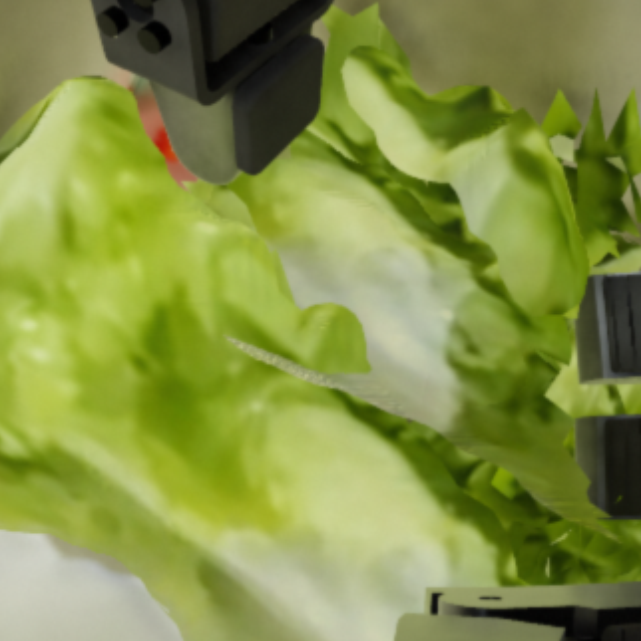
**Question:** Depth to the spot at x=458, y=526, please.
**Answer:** Approx. 10.0 centimetres

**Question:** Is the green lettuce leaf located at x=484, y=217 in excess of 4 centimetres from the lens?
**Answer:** Yes

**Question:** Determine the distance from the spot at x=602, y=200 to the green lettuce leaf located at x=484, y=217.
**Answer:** Approx. 4.3 centimetres

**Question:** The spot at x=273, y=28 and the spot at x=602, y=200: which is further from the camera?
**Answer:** The spot at x=602, y=200

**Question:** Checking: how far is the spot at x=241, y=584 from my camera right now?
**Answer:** Approx. 11.9 centimetres

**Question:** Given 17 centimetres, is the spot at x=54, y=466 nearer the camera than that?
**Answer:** Yes

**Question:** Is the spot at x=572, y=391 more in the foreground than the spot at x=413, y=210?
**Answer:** No

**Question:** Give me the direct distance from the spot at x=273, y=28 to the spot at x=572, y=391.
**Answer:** Approx. 14.3 centimetres

